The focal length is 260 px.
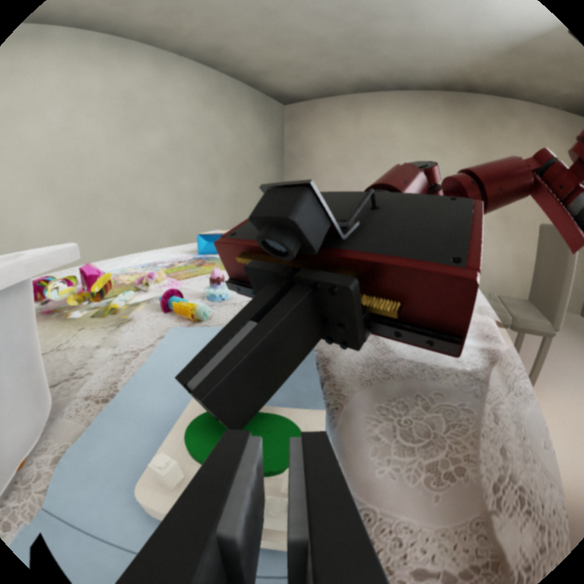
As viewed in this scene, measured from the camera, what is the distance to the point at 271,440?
8.9 cm

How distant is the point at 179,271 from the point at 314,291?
1.338 ft

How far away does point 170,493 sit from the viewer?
0.064 m

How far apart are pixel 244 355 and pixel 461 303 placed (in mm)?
81

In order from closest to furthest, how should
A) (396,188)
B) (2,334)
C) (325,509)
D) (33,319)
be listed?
(325,509) → (2,334) → (33,319) → (396,188)

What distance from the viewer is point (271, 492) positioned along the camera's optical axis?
0.069m

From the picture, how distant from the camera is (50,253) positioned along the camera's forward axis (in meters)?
0.086

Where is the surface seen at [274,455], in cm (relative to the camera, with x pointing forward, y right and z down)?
(8.2, -0.6, 5.9)

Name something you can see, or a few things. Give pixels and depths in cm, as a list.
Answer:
- magenta toy build (43, 287): 22.1 cm
- small white brick (162, 463): 6.5 cm

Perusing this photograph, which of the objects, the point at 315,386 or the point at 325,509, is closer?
the point at 325,509

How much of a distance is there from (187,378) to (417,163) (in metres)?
0.287

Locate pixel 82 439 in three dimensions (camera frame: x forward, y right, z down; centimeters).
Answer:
(8.5, -10.2, 7.2)

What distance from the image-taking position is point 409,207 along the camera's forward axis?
0.425 ft

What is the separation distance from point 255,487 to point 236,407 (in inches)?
1.82

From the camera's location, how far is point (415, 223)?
4.50 inches

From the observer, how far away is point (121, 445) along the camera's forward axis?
0.090 m

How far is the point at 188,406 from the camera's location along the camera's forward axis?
109 mm

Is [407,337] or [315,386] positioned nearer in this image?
[407,337]
